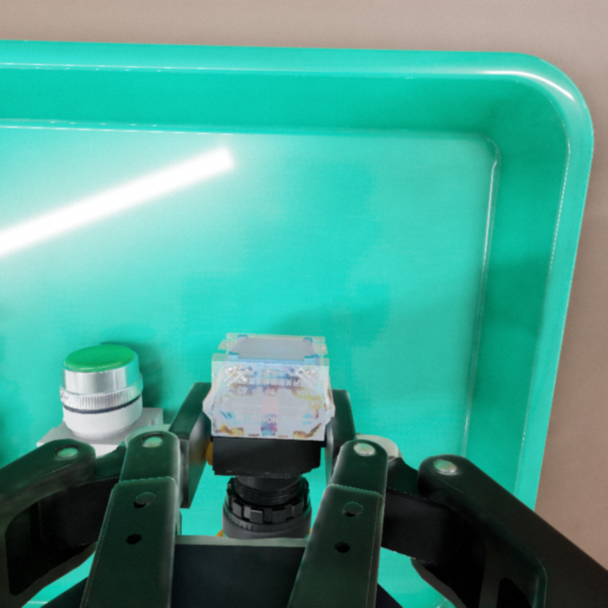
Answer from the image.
Tell me how far it is between the spot at (x=53, y=201) and the button at (x=255, y=430).
1: 14 inches
2: 5 inches
3: 8 inches
2

Depth reading at the spot at (x=53, y=201)?
1: 7 inches
2: 3 inches
1

quick check: the spot at (x=564, y=363) or the spot at (x=373, y=73) closer to cam?
1: the spot at (x=564, y=363)
2: the spot at (x=373, y=73)
2

Between the spot at (x=564, y=363) and the spot at (x=373, y=73), what's the distance?
1: 10 inches
2: 19 inches
3: 5 inches
4: 3 inches
3

